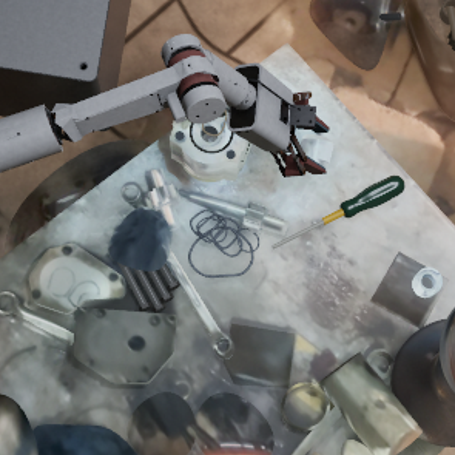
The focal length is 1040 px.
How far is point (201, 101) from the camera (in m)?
1.11
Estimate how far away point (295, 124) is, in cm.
131.3
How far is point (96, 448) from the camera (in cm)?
132.4
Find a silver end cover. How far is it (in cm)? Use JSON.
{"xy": [64, 292], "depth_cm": 137.2}
